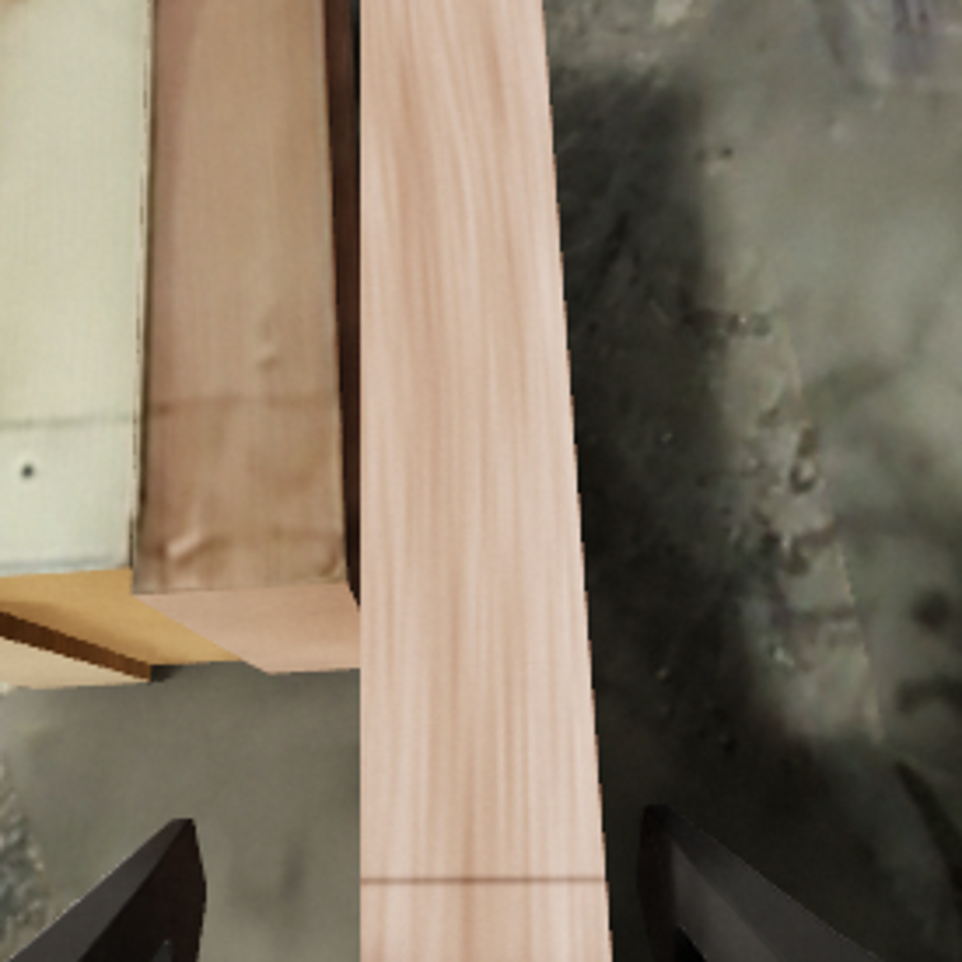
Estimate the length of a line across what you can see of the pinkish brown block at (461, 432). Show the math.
Real size ≈ 2.4 cm
Edge pixels: (360, 432), (573, 432)
Size in pixels = 573 - 360 = 213 px
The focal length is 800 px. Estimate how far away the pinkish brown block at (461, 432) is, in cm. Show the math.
Distance from the camera = focal length * real size / size in pixels = 800 * 2.4 / 213 = 9.0 cm
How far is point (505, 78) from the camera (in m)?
0.103
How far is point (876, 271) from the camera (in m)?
0.184
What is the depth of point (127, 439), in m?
0.093
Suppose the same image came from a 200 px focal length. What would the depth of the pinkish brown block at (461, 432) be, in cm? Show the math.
Distance from the camera = focal length * real size / size in pixels = 200 * 2.4 / 213 = 2.3 cm
